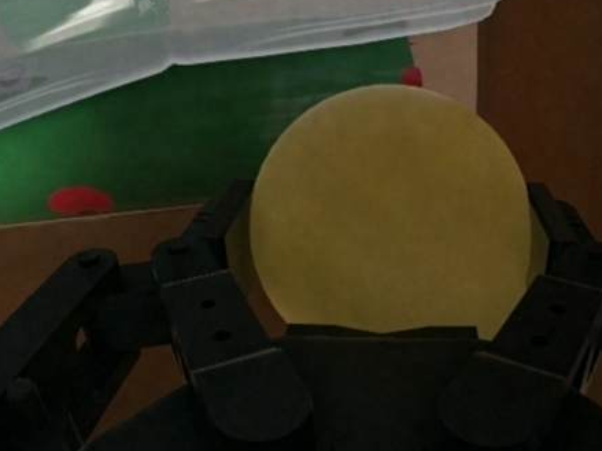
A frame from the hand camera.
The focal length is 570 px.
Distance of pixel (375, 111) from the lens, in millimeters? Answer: I'd say 124 millimeters.
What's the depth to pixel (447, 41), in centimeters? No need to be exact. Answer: Roughly 24 centimeters.
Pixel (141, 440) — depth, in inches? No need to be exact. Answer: I'd estimate 3 inches.
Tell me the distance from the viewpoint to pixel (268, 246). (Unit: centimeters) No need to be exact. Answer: Approximately 13 centimeters.
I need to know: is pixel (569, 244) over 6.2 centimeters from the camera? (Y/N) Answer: Y
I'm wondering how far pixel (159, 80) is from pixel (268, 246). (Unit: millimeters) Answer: That's roughly 82 millimeters.
